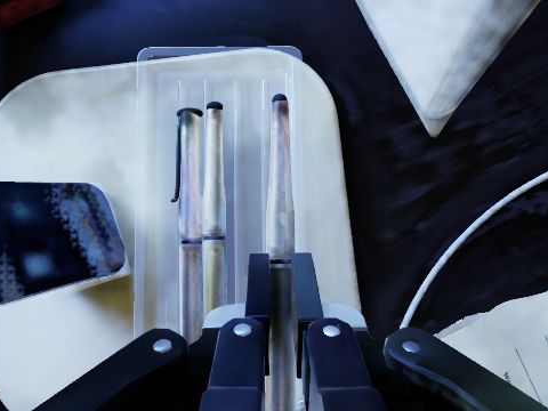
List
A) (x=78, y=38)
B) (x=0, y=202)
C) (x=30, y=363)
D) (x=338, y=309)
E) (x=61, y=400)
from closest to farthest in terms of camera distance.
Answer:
1. (x=61, y=400)
2. (x=338, y=309)
3. (x=0, y=202)
4. (x=30, y=363)
5. (x=78, y=38)

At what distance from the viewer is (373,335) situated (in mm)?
206

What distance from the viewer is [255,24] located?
222 mm

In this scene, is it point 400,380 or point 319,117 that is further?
point 319,117

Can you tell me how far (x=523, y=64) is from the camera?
0.221 meters

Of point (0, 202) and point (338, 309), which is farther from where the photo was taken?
point (0, 202)

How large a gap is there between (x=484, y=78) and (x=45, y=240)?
0.718ft

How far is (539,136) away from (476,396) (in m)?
0.178

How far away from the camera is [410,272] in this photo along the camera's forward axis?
21.0 cm

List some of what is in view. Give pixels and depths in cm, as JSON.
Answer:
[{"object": "silver rod", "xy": [190, 270], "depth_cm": 18.0}, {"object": "white charging cable", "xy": [410, 314], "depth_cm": 19.6}]

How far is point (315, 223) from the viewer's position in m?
0.203

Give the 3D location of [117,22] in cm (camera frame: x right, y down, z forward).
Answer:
(-8.3, -9.7, 22.1)

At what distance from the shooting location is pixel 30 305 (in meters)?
0.196

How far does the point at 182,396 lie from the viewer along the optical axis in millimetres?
98

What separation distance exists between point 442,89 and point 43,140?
19.1 cm

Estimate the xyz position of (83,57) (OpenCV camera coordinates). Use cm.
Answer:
(-10.0, -7.8, 21.9)

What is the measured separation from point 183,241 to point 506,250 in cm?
15.8

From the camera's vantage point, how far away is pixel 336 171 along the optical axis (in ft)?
0.674
